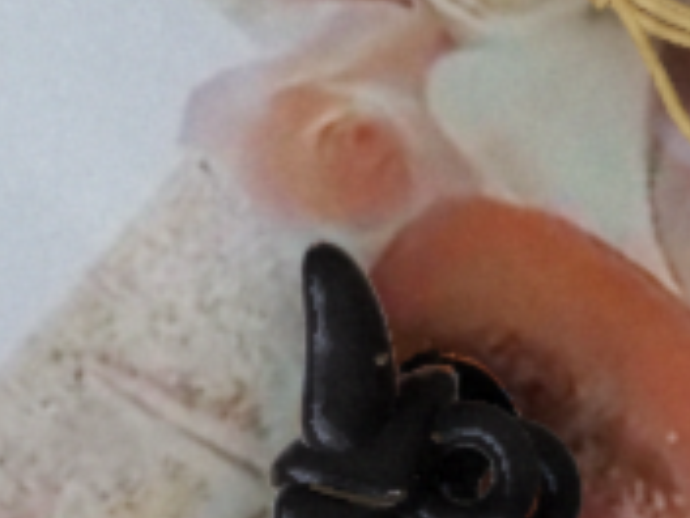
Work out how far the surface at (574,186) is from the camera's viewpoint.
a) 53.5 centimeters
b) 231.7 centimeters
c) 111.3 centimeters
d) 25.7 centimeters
d) 25.7 centimeters
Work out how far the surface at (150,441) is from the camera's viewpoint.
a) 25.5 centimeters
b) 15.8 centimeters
a) 25.5 centimeters
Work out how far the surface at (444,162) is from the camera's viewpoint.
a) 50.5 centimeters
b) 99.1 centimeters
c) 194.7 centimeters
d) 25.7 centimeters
d) 25.7 centimeters
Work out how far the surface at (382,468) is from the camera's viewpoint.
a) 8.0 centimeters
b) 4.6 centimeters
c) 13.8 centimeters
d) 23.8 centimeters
d) 23.8 centimeters
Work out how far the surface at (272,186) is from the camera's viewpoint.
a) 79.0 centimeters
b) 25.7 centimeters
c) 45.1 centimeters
b) 25.7 centimeters
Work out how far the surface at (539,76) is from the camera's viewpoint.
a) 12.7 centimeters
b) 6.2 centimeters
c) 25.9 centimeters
c) 25.9 centimeters
